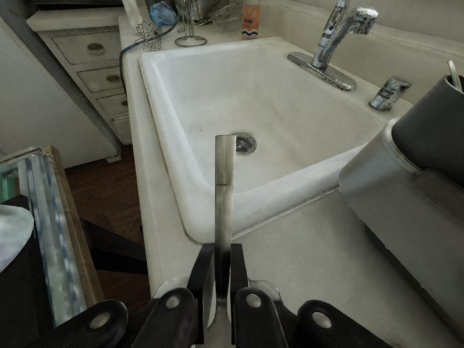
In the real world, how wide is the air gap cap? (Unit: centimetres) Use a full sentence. Edge to edge, the air gap cap spans 4.2cm.
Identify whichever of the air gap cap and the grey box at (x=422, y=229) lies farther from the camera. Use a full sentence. Out of the air gap cap and the grey box at (x=422, y=229), the one further from the camera is the air gap cap.
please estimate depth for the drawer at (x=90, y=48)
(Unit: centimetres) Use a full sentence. Looking through the camera, the drawer at (x=90, y=48) is about 89.3cm away.
